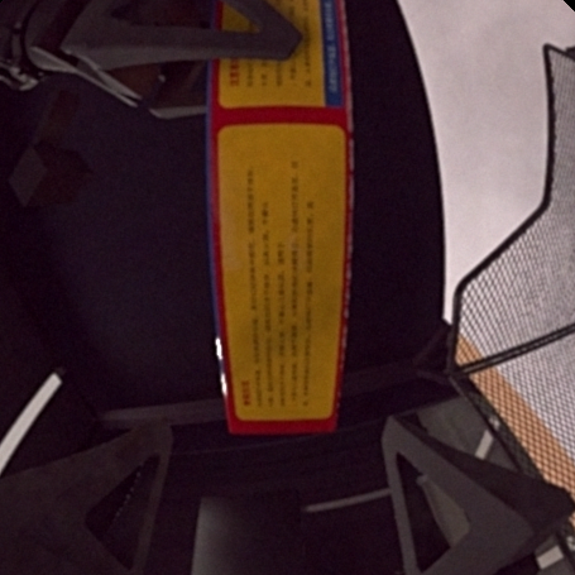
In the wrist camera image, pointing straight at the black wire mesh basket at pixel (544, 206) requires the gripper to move up.
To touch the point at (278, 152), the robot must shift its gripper 0.001 metres to the right, 0.103 metres up and 0.021 metres forward.
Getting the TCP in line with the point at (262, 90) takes 0.005 metres to the left and 0.128 metres up.
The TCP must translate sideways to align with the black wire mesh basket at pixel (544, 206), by 0.126 metres to the right.
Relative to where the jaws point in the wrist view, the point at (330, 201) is 0.085 metres up.
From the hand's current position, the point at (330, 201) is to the right.
